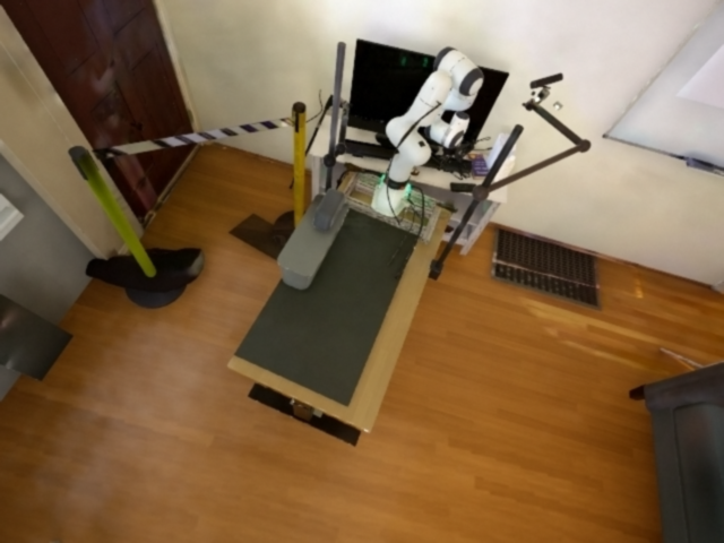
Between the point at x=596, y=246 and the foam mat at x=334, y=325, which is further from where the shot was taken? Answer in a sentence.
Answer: The point at x=596, y=246 is further.
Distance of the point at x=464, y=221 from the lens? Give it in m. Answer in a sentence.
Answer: Its depth is about 1.45 metres.
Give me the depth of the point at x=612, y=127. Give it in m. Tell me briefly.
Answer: Close to 2.07 metres.
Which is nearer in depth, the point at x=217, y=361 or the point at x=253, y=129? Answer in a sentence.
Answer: The point at x=253, y=129 is closest.
